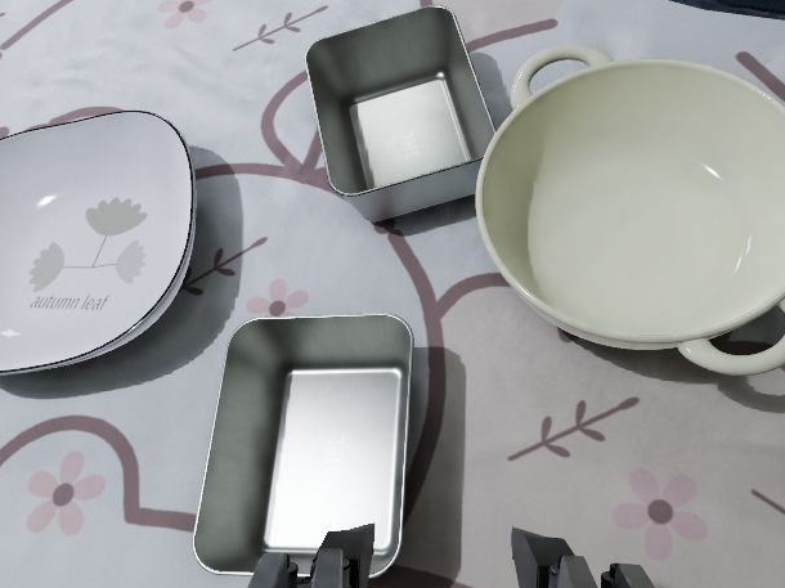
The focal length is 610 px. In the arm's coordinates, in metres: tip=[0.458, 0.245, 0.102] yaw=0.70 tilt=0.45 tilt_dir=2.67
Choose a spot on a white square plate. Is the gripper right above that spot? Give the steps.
White square plate: at (57, 221)
Where the gripper would land: (469, 550)
Gap right in the picture ≈ -0.291 m
Gap up in the picture ≈ 0.216 m
Picture right, in the arm's axes = (cos(yaw), sin(yaw)) = (cos(0.70), sin(0.70)) = (0.765, 0.644)
Picture up, in the arm's axes = (-sin(yaw), cos(yaw)) = (-0.644, 0.765)
Move = gap right × picture right + gap up × picture up = -0.291 × (0.765, 0.644) + 0.216 × (-0.644, 0.765) = (-0.362, -0.022) m
New position = tip + move = (0.458, 0.245) + (-0.362, -0.022) = (0.096, 0.223) m
Length of the move = √((-0.362)² + (-0.022)²) = 0.363 m
Lined up (within 0.02 m)? 0.363 ≥ 0.02, so no
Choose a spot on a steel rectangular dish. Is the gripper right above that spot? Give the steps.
Steel rectangular dish: at (400, 82)
Where the gripper would land: (469, 550)
Gap right in the picture ≈ -0.051 m
Gap up in the picture ≈ 0.316 m
Picture right, in the arm's axes = (cos(yaw), sin(yaw)) = (cos(0.70), sin(0.70)) = (0.765, 0.644)
Picture up, in the arm's axes = (-sin(yaw), cos(yaw)) = (-0.644, 0.765)
Move = gap right × picture right + gap up × picture up = -0.051 × (0.765, 0.644) + 0.316 × (-0.644, 0.765) = (-0.243, 0.209) m
New position = tip + move = (0.458, 0.245) + (-0.243, 0.209) = (0.215, 0.454) m
Length of the move = √((-0.243)² + 0.209²) = 0.321 m
Lined up (within 0.02 m)? 0.321 ≥ 0.02, so no
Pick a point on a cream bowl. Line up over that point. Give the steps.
Cream bowl: at (622, 169)
Where the gripper would land: (469, 550)
Gap right in the picture ≈ 0.094 m
Gap up in the picture ≈ 0.226 m
Picture right, in the arm's axes = (cos(yaw), sin(yaw)) = (cos(0.70), sin(0.70)) = (0.765, 0.644)
Picture up, in the arm's axes = (-sin(yaw), cos(yaw)) = (-0.644, 0.765)
Move = gap right × picture right + gap up × picture up = 0.094 × (0.765, 0.644) + 0.226 × (-0.644, 0.765) = (-0.074, 0.233) m
New position = tip + move = (0.458, 0.245) + (-0.074, 0.233) = (0.384, 0.478) m
Length of the move = √((-0.074)² + 0.233²) = 0.244 m
Lined up to begin with (within 0.02 m)? 0.244 ≥ 0.02, so no
